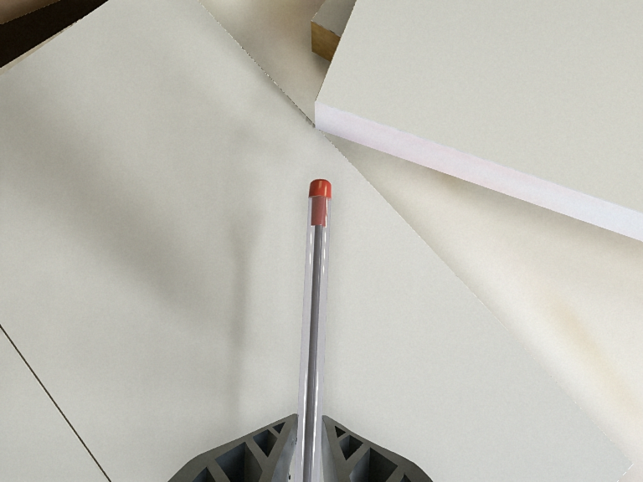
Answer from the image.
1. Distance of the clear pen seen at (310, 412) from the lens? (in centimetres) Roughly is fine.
roughly 10 centimetres
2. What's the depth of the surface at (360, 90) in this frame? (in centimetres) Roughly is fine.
roughly 12 centimetres
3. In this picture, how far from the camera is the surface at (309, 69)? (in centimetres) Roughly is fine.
roughly 16 centimetres
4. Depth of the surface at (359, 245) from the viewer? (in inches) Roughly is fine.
roughly 5 inches
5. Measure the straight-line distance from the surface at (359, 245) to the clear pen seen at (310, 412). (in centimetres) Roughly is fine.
roughly 5 centimetres
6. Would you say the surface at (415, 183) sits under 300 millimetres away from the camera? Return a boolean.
true
